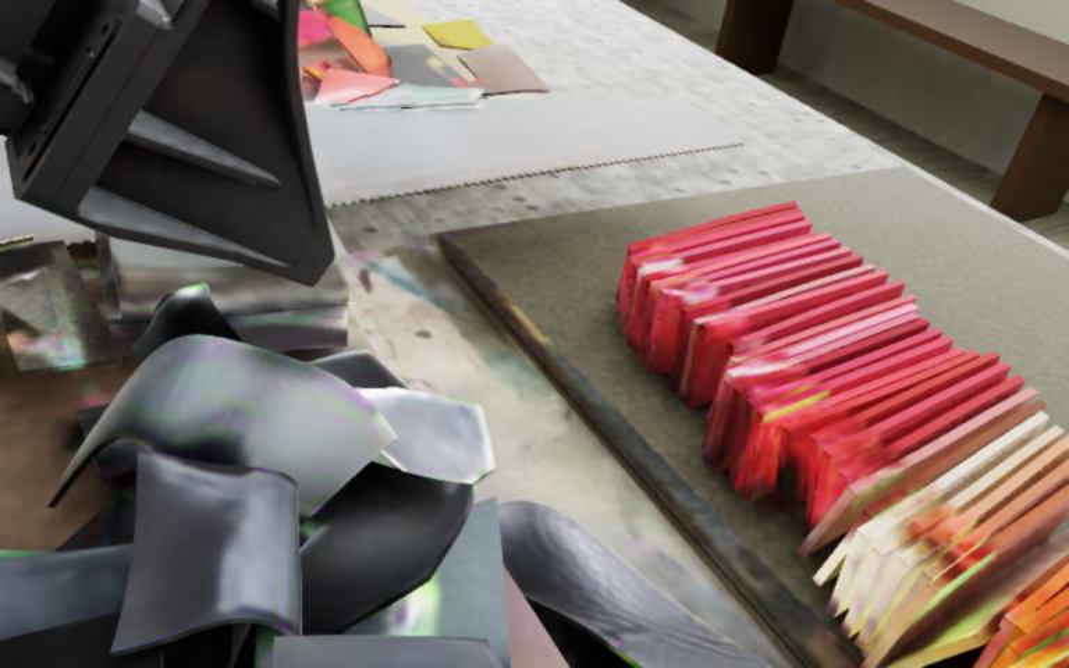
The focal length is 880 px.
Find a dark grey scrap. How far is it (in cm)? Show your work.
Pixel: (233, 564)
Opposite edges: (132, 552), (300, 576)
Size in the image = sqrt((300 - 132)^2 + (576 - 552)^2) = 170 px
Actual size: about 3.4 cm
Depth = focal length * actual size / size in the image = 880 * 3.4 / 170 = 17.6 cm
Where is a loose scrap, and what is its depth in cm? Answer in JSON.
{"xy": [54, 308], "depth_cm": 25.4}
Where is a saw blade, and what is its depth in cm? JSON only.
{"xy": [444, 144], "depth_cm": 37.9}
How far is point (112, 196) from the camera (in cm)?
20.6
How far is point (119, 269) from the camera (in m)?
0.24
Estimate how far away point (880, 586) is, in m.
0.24
